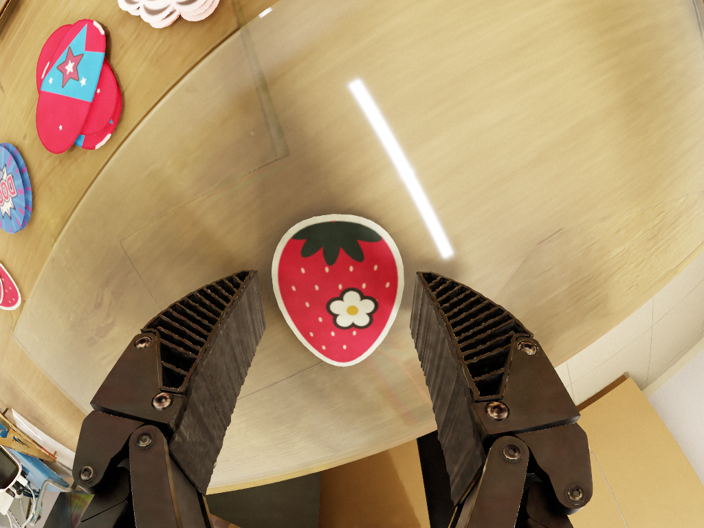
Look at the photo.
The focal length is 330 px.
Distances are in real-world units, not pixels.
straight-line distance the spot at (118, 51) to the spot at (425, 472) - 20.2 inches
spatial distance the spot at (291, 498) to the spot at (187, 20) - 50.0 inches
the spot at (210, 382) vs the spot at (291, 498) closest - the spot at (210, 382)
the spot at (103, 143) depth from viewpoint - 3.9 inches
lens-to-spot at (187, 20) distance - 3.3 inches
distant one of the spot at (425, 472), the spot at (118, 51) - the spot at (425, 472)
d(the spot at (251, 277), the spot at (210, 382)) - 1.8 inches
